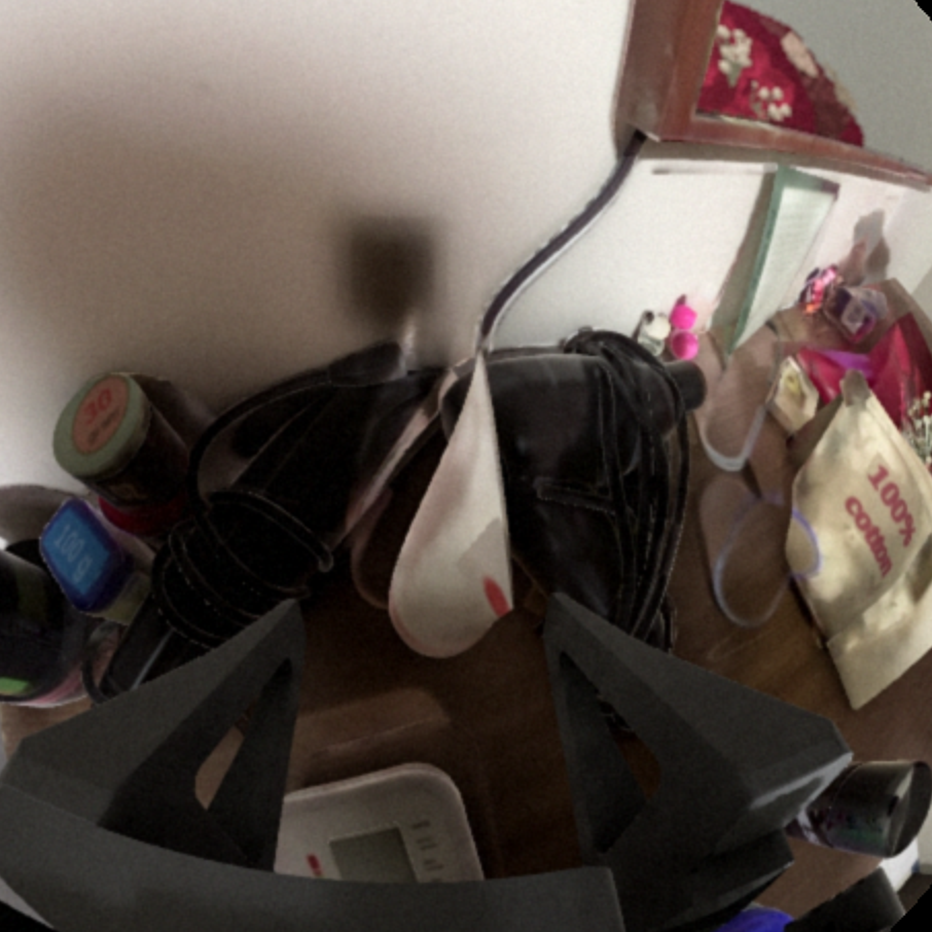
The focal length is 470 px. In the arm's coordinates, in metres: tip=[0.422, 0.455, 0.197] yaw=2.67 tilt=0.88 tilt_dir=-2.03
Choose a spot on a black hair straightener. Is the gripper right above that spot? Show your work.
Black hair straightener: at (237, 572)
Going straight down, the gripper lands at: (426, 656)
Gap right in the picture ≈ -0.089 m
Gap up in the picture ≈ 0.033 m
Picture right, in the arm's axes = (cos(yaw), sin(yaw)) = (cos(2.67), sin(2.67)) = (-0.891, 0.454)
Picture up, in the arm's axes = (-sin(yaw), cos(yaw)) = (-0.454, -0.891)
Move = gap right × picture right + gap up × picture up = -0.089 × (-0.891, 0.454) + 0.033 × (-0.454, -0.891) = (0.064, -0.070) m
New position = tip + move = (0.422, 0.455) + (0.064, -0.070) = (0.486, 0.385) m
Distance to move = √(0.064² + (-0.070)²) = 0.095 m
Lined up (within 0.02 m)? 0.095 ≥ 0.02, so no
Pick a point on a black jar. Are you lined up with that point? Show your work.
Black jar: at (31, 626)
Going straight down, the gripper lands at: (426, 656)
Gap right in the picture ≈ -0.202 m
Gap up in the picture ≈ -0.011 m (measured in the arm's xy plane; from this camera angle, the point appears above the landing spot)
Picture right, in the arm's axes = (cos(yaw), sin(yaw)) = (cos(2.67), sin(2.67)) = (-0.891, 0.454)
Picture up, in the arm's axes = (-sin(yaw), cos(yaw)) = (-0.454, -0.891)
Move = gap right × picture right + gap up × picture up = -0.202 × (-0.891, 0.454) + (-0.011) × (-0.454, -0.891) = (0.185, -0.082) m
New position = tip + move = (0.422, 0.455) + (0.185, -0.082) = (0.607, 0.373) m
Distance to move = √(0.185² + (-0.082)²) = 0.202 m
Lined up (within 0.02 m)? 0.202 ≥ 0.02, so no
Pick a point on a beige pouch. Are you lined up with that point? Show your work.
Beige pouch: at (858, 667)
Going straight down, the gripper lands at: (426, 656)
Gap right in the picture ≈ 0.288 m
Gap up in the picture ≈ -0.056 m
Picture right, in the arm's axes = (cos(yaw), sin(yaw)) = (cos(2.67), sin(2.67)) = (-0.891, 0.454)
Picture up, in the arm's axes = (-sin(yaw), cos(yaw)) = (-0.454, -0.891)
Move = gap right × picture right + gap up × picture up = 0.288 × (-0.891, 0.454) + (-0.056) × (-0.454, -0.891) = (-0.231, 0.181) m
New position = tip + move = (0.422, 0.455) + (-0.231, 0.181) = (0.191, 0.636) m
Distance to move = √((-0.231)² + 0.181²) = 0.293 m
Lined up (within 0.02 m)? 0.293 ≥ 0.02, so no
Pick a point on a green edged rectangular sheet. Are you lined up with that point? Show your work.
Green edged rectangular sheet: at (778, 258)
Going straight down, the gripper lands at: (426, 656)
Gap right in the picture ≈ 0.284 m
Gap up in the picture ≈ 0.239 m
Picture right, in the arm's axes = (cos(yaw), sin(yaw)) = (cos(2.67), sin(2.67)) = (-0.891, 0.454)
Picture up, in the arm's axes = (-sin(yaw), cos(yaw)) = (-0.454, -0.891)
Move = gap right × picture right + gap up × picture up = 0.284 × (-0.891, 0.454) + 0.239 × (-0.454, -0.891) = (-0.362, -0.084) m
New position = tip + move = (0.422, 0.455) + (-0.362, -0.084) = (0.060, 0.371) m
Distance to move = √((-0.362)² + (-0.084)²) = 0.372 m
Lined up (within 0.02 m)? 0.372 ≥ 0.02, so no
